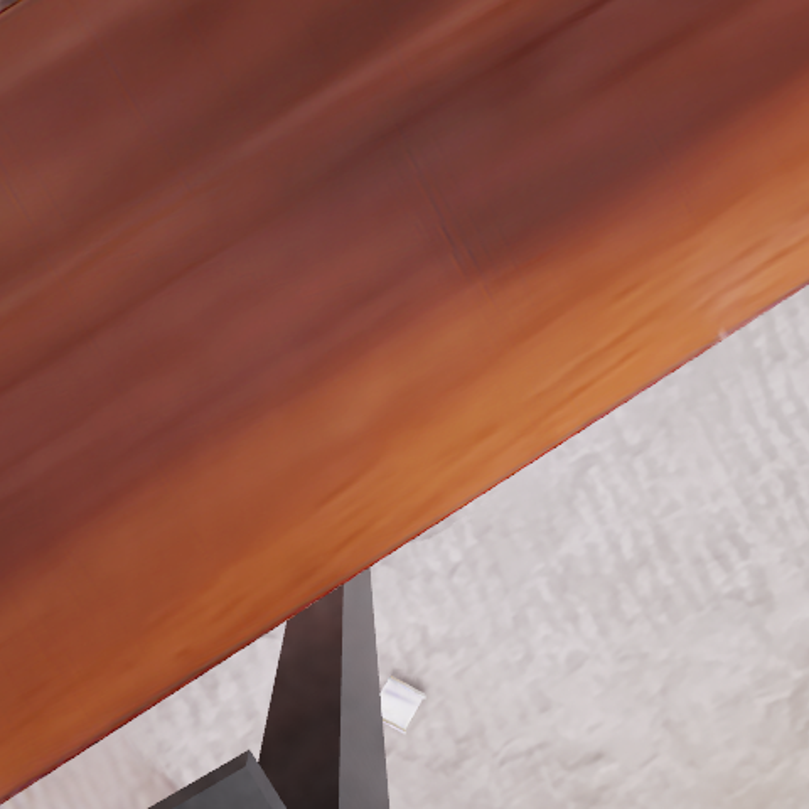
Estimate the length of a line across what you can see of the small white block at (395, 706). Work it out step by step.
True size ≈ 5.2 cm
Edge pixels: (386, 724), (408, 684)
Size in the image = sqrt((408 - 386)^2 + (724 - 684)^2) = 46 px
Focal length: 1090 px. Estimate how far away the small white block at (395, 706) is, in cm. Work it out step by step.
Depth = focal length * true size / size in the image = 1090 * 5.2 / 46 = 123.2 cm
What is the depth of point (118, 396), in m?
0.29
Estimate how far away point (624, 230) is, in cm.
29.2
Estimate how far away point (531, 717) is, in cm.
122.7
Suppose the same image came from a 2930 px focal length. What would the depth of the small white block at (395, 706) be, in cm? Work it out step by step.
Depth = focal length * true size / size in the image = 2930 * 5.2 / 46 = 331.2 cm
